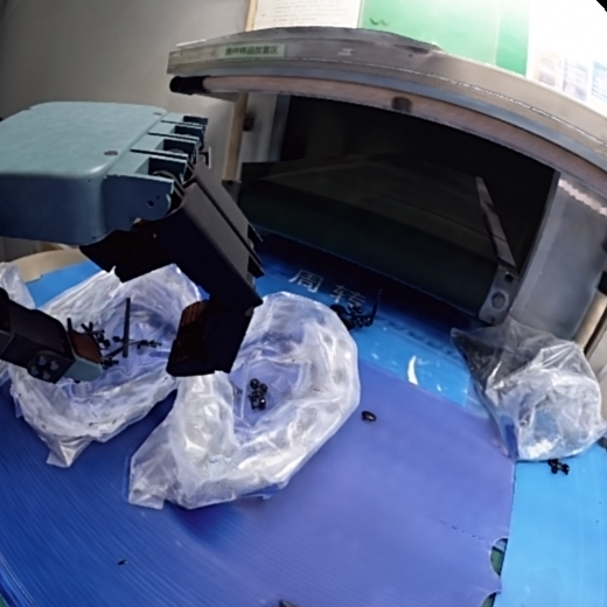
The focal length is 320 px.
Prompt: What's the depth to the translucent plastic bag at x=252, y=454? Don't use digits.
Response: One hundred seventy-eight millimetres.

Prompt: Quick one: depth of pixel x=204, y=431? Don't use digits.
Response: One hundred eighty-five millimetres.

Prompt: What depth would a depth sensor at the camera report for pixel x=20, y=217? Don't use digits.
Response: Seventy-nine millimetres.

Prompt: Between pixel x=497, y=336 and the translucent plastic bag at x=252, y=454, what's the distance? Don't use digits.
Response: Three hundred ninety-three millimetres.

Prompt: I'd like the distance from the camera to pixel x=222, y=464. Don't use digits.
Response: One hundred fifty-nine millimetres.

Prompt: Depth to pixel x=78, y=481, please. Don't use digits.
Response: One hundred fifty-two millimetres.

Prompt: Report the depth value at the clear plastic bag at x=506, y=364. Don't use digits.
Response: Three hundred forty-six millimetres.

